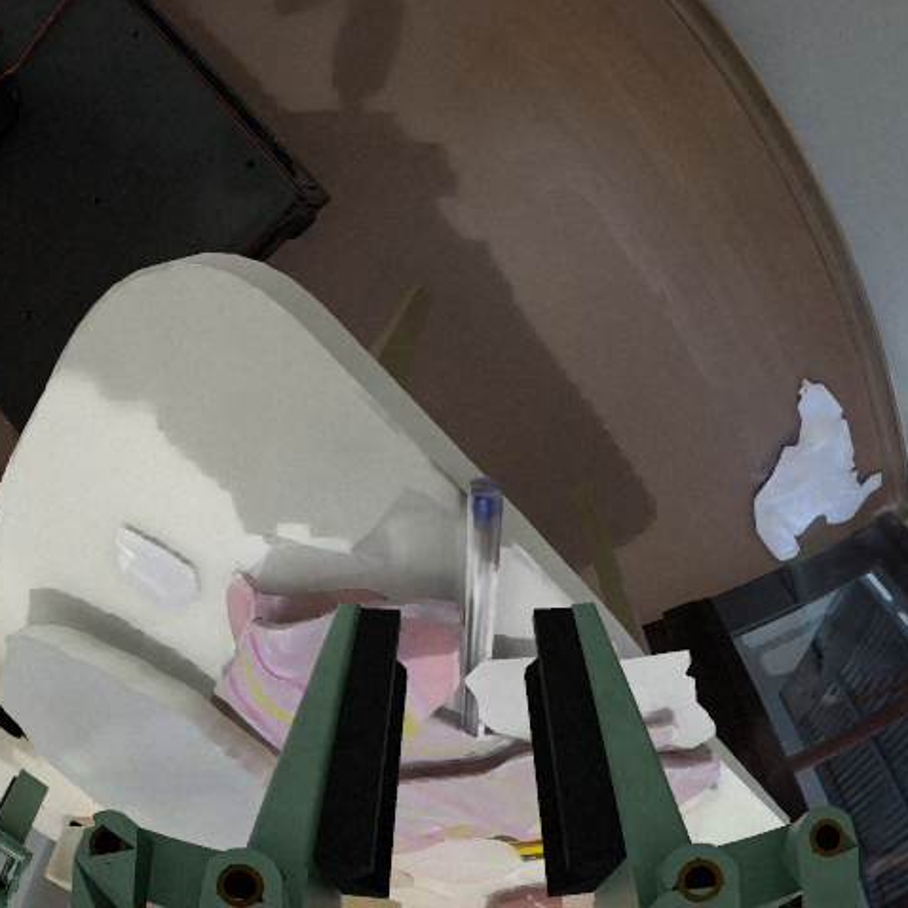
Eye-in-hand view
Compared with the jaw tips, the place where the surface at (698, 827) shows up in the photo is lower.
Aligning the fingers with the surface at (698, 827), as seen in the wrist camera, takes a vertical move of 24.7cm down.
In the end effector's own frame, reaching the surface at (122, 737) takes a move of 12.5cm to the left, 7.5cm down and 0.5cm forward.
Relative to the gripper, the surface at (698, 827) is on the right.
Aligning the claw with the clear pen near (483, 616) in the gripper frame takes 0.5cm to the right and 2.1cm down.
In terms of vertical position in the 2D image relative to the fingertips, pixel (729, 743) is further down.
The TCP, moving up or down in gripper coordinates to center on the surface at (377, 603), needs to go 1.2cm down.
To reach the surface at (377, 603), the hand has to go left.
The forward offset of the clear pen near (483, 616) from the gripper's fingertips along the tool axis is 3.0cm.
